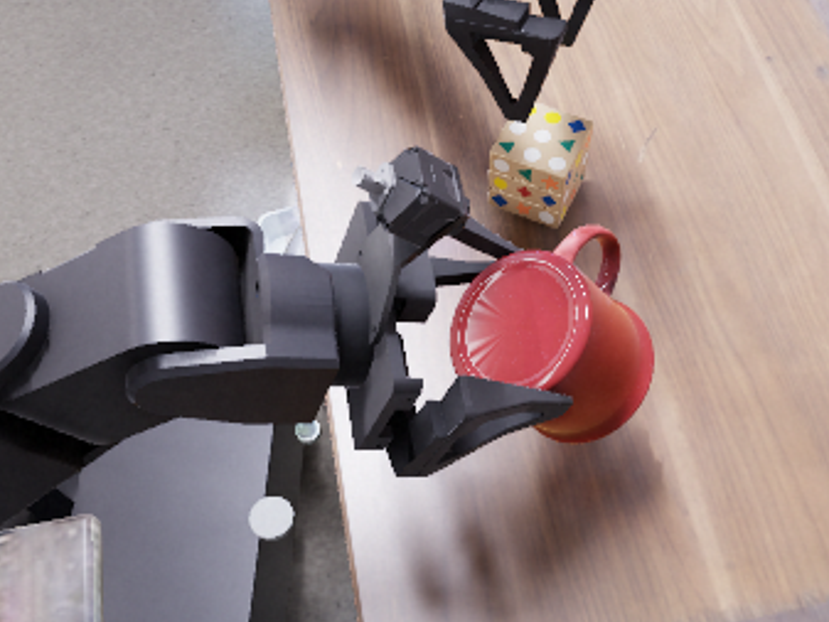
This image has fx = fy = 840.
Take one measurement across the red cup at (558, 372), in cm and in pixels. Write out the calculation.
True span ≈ 11.1 cm
Opposite edges: (518, 253), (582, 442)
Span in pixels = √((582 - 518)² + (442 - 253)²) = 200 px
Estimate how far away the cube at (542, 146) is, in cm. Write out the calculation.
True span ≈ 7.6 cm
Opposite edges: (518, 213), (556, 111)
Span in pixels = √((556 - 518)² + (213 - 111)²) = 109 px
Depth = focal length × true span / span in pixels = 840 × 7.6 / 109 = 58.6 cm
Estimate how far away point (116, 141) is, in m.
1.78
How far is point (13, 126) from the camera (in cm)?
178.7
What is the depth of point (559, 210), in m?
0.60
